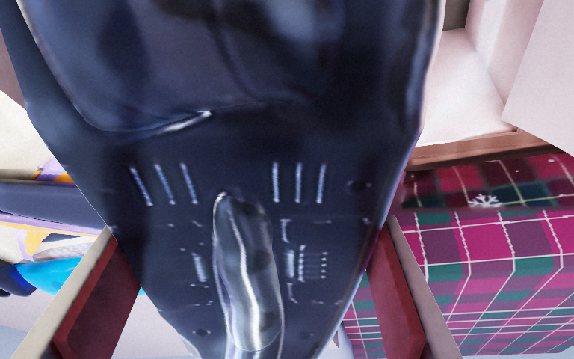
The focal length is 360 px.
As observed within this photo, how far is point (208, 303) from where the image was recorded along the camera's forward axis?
0.127 meters

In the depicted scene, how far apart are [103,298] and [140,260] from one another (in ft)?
0.050

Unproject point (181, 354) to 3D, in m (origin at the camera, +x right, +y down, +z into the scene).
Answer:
(-0.291, 0.486, 1.006)

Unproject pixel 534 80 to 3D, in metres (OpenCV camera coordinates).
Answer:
(0.134, -0.054, 0.197)

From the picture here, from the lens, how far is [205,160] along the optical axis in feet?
0.273

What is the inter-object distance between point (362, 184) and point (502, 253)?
124.5 cm

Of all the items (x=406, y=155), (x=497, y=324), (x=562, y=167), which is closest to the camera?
(x=406, y=155)

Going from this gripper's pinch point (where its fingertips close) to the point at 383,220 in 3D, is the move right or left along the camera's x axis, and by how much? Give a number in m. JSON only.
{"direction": "right", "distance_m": 0.038}

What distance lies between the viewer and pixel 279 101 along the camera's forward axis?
2.75 inches

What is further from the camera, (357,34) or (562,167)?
(562,167)

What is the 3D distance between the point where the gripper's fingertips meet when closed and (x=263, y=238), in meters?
0.016

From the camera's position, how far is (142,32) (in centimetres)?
5.3

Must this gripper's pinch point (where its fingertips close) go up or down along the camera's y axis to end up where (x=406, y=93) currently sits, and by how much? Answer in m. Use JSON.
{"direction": "up", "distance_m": 0.039}

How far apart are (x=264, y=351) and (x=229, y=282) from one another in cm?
4.2

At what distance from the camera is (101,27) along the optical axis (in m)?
0.053

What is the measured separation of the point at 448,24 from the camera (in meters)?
0.295

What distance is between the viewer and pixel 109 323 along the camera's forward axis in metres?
0.099

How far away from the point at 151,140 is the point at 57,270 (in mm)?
490

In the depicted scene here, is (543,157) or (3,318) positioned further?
(543,157)

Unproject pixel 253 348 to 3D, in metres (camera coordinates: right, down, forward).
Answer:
(-0.013, 0.065, 0.140)

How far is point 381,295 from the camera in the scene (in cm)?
10.6

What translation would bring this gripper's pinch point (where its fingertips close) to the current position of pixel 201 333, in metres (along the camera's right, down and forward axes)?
(-0.023, 0.038, 0.020)

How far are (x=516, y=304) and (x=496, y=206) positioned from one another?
1.545 feet

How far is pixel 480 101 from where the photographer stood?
0.251 metres

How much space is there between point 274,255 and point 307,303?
0.090 feet

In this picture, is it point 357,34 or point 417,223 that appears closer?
point 357,34

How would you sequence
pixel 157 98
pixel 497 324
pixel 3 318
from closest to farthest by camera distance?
pixel 157 98
pixel 3 318
pixel 497 324
